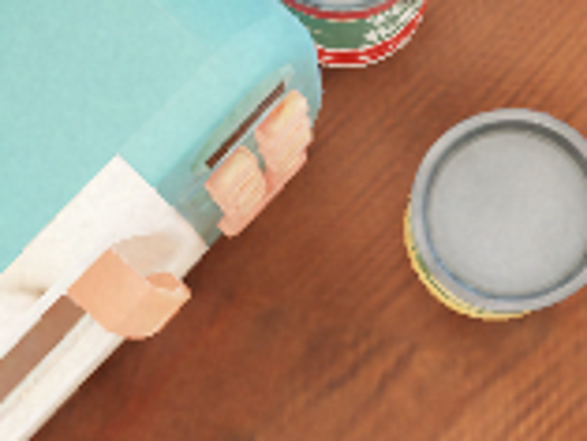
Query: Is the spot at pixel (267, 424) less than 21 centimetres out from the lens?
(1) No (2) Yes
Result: 1
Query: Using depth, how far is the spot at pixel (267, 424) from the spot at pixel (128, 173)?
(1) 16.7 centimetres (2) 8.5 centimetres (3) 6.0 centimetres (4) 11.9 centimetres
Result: 1
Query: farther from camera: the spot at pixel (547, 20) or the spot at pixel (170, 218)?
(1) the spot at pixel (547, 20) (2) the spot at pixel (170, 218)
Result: 1
